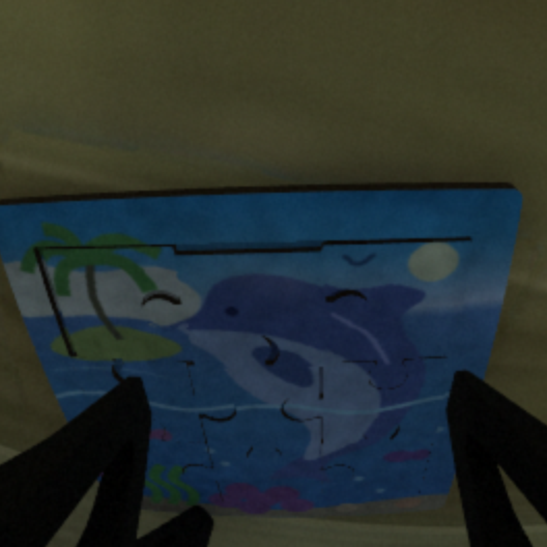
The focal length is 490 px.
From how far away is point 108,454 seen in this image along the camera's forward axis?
3.44 inches

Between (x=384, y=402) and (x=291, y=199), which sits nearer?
(x=291, y=199)

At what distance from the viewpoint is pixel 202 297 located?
13.4 cm

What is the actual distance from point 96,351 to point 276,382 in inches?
2.26

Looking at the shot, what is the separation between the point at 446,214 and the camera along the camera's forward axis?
11.7cm

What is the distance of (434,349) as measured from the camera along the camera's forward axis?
0.140 metres

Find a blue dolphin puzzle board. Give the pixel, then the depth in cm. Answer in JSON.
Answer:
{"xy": [110, 220], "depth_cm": 12.3}

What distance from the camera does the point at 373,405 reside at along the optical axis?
153 mm

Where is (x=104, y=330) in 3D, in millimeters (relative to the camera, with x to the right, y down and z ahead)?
(-51, 18, 142)

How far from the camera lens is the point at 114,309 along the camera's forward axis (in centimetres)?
13.8

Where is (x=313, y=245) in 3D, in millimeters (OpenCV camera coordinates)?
(10, -7, 126)

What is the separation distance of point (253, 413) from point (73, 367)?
0.062 meters

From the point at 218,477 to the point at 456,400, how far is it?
110mm

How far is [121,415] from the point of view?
0.095m

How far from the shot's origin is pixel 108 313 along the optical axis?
0.139 m

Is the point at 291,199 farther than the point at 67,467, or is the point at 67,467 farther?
the point at 291,199

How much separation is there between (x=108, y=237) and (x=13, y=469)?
0.236 ft

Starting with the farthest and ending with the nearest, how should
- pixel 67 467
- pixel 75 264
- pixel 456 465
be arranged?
pixel 75 264
pixel 456 465
pixel 67 467
